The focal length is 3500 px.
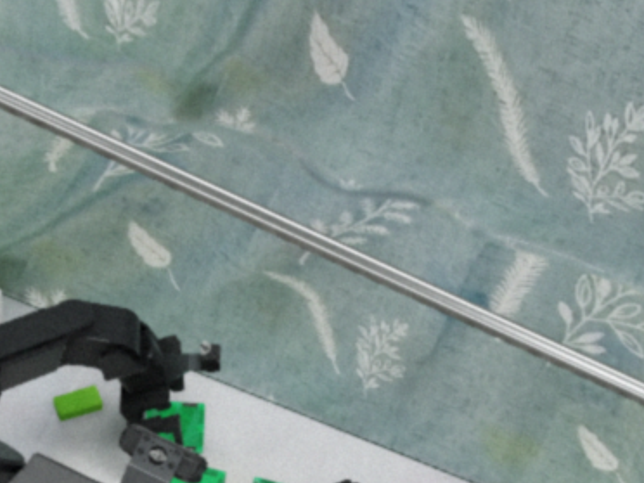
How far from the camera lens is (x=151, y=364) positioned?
4309 mm

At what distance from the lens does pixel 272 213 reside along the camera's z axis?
2.96 metres

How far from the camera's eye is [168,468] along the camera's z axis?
371.9 cm

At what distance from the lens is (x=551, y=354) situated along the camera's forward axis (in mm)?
2896

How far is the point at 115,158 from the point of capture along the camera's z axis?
2.99 m
